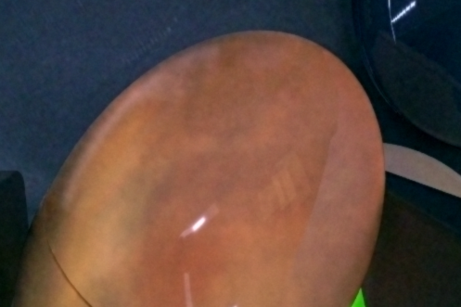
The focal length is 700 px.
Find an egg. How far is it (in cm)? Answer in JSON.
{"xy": [271, 160], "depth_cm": 7.1}
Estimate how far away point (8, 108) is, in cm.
19.0
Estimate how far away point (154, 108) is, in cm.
7.7
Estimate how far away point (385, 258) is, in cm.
8.4
